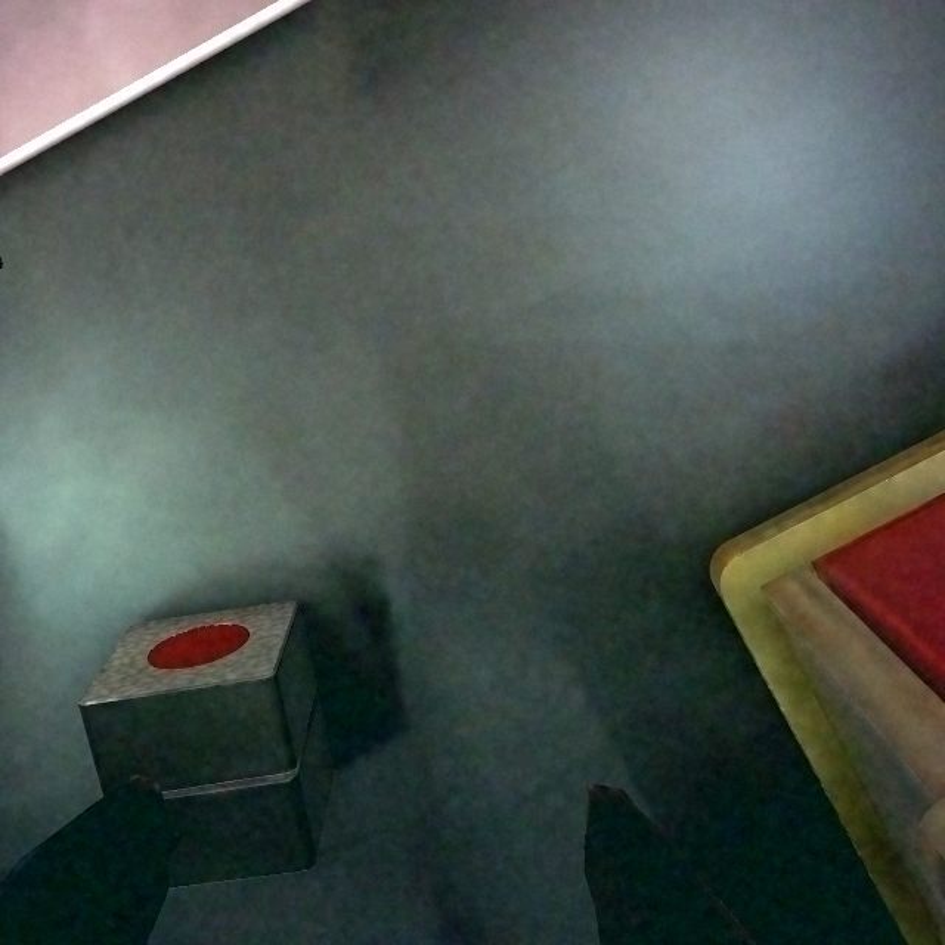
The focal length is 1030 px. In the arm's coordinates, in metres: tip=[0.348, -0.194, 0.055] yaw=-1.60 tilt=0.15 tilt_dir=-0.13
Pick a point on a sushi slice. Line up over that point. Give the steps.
Sushi slice: at (192, 699)
Where the gripper would land: (405, 617)
Error right in the image ≈ -0.037 m
Error up in the image ≈ 0.001 m
Image right, in the arm's axes = (cos(yaw), sin(yaw)) = (cos(-1.60), sin(-1.60)) = (-0.029, -1.000)
Image up, in the arm's axes = (-sin(yaw), cos(yaw)) = (1.000, -0.029)
Move = error right · image right + error up · image up = -0.037 · (-0.029, -1.000) + 0.001 · (1.000, -0.029) = (0.002, 0.037) m
Target = tip + move = (0.348, -0.194) + (0.002, 0.037) = (0.350, -0.157) m
Distance to move = √(0.002² + 0.037²) = 0.037 m
Lined up before the move (within 0.02 m)? 0.037 ≥ 0.02, so no
